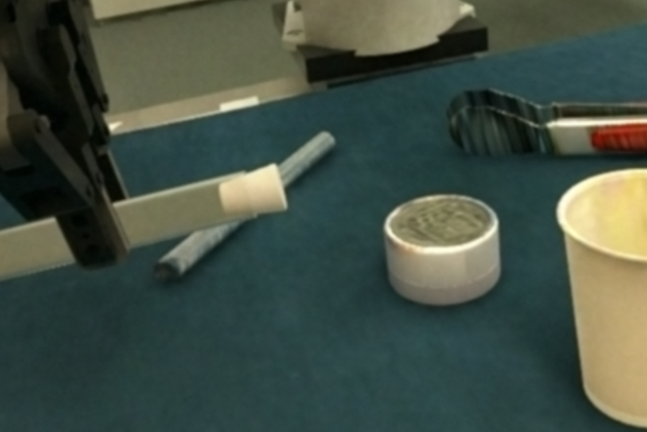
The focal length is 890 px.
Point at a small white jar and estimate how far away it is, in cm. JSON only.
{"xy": [458, 229], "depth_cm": 46.6}
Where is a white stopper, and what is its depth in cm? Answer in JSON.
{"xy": [265, 202], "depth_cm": 38.4}
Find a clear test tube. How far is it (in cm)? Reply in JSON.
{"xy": [3, 264], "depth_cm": 37.9}
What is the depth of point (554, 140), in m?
0.597
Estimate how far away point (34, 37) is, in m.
0.319
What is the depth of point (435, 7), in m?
0.802
